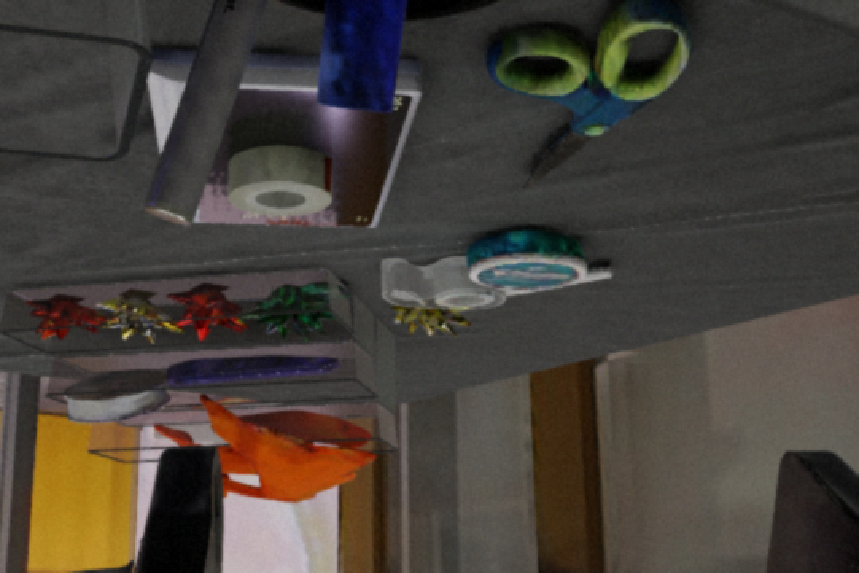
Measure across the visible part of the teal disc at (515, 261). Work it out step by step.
Real span: about 7.6 cm
Edges: (466, 261), (584, 261)
Span in pixels = 584 - 466 = 118 px
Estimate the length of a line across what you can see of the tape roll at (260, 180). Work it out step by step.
Real span: about 5.1 cm
Edges: (229, 180), (332, 180)
Span in pixels = 332 - 229 = 103 px
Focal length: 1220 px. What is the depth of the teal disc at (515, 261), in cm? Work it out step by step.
Distance from the camera = focal length * real span / span in pixels = 1220 * 7.6 / 118 = 78.6 cm
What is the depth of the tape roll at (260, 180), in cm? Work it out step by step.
Distance from the camera = focal length * real span / span in pixels = 1220 * 5.1 / 103 = 60.4 cm
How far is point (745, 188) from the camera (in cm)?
70.7
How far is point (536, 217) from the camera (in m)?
0.758
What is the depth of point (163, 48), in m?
0.536
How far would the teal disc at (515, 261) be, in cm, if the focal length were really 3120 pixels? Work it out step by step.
Distance from the camera = focal length * real span / span in pixels = 3120 * 7.6 / 118 = 200.9 cm
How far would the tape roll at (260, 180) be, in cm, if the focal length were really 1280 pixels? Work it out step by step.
Distance from the camera = focal length * real span / span in pixels = 1280 * 5.1 / 103 = 63.4 cm
